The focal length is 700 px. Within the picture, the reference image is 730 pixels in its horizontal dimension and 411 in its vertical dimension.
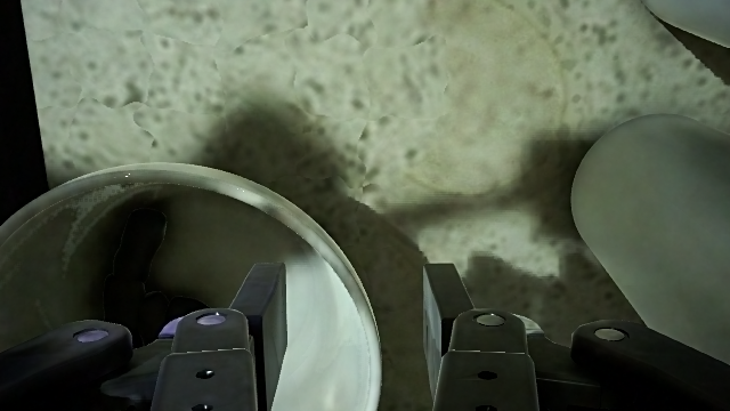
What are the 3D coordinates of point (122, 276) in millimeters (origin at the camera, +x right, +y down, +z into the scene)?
(-108, 32, 312)

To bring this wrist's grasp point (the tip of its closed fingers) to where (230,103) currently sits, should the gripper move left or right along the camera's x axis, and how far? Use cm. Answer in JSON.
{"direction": "left", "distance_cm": 5.6}

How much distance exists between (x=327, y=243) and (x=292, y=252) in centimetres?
8.0

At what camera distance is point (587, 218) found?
0.291 meters

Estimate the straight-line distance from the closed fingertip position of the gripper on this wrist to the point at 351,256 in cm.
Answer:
16.7

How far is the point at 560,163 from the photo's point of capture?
0.317 meters

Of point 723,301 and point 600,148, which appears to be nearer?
point 723,301

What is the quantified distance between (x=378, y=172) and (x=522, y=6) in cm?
9.5

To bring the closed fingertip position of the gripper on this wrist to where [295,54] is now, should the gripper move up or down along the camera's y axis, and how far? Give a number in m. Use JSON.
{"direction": "up", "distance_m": 0.087}

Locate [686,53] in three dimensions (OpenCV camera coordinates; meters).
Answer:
(0.138, -0.065, 0.302)

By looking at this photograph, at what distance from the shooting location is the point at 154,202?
1.023 feet

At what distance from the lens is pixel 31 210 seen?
0.237 metres

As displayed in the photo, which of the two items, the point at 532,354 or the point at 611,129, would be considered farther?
the point at 611,129

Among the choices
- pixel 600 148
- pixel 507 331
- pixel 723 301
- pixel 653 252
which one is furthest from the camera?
pixel 600 148

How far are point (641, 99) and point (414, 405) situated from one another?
18.4cm

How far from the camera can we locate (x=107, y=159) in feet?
1.034

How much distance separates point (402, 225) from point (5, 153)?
7.36 inches

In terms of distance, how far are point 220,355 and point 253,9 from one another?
226 millimetres

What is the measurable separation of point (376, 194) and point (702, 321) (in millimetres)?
161

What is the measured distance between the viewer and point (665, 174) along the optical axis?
0.244 metres

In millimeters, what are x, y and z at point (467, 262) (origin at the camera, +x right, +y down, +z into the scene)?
(48, 27, 333)

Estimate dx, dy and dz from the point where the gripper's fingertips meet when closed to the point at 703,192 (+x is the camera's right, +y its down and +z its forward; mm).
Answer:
(108, -26, 55)

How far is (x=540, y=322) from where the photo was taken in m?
0.344

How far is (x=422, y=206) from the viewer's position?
324 millimetres

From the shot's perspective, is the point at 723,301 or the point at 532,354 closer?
the point at 532,354

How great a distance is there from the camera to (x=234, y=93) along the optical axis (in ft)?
1.003

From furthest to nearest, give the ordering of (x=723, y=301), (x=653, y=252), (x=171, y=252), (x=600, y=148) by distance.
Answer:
(x=171, y=252) → (x=600, y=148) → (x=653, y=252) → (x=723, y=301)
